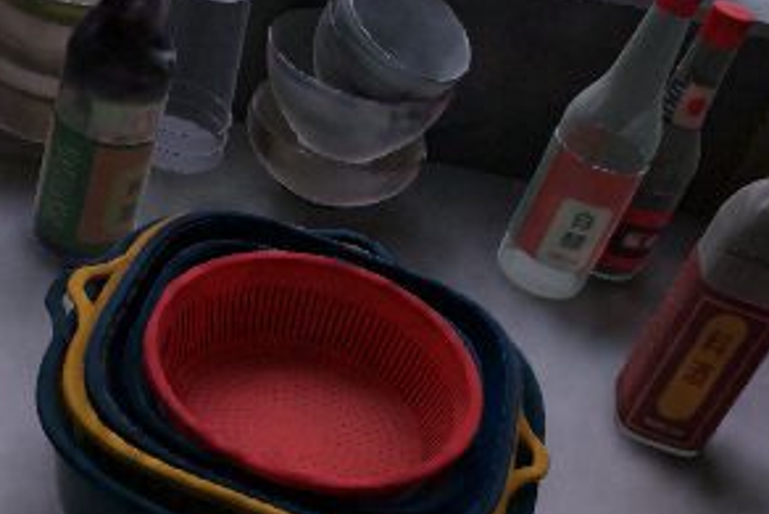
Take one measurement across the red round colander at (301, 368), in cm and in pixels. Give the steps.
True span ~ 17.1 cm
Edges: (155, 310), (473, 437)
Span in the image = sqrt((473 - 155)**2 + (437 - 310)**2) = 342 px
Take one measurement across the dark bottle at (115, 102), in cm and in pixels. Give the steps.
True span ~ 6.5 cm
Edges: (58, 90), (163, 113)
Span in the image = sqrt((163 - 58)**2 + (113 - 90)**2) = 107 px
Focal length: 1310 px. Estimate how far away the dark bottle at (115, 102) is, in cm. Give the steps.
Distance = focal length * true span / span in the image = 1310 * 6.5 / 107 = 79.6 cm
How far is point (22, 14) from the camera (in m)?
0.861
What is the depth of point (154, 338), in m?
0.647
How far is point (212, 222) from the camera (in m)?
0.731
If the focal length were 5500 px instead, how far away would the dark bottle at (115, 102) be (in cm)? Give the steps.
Distance = focal length * true span / span in the image = 5500 * 6.5 / 107 = 334.1 cm
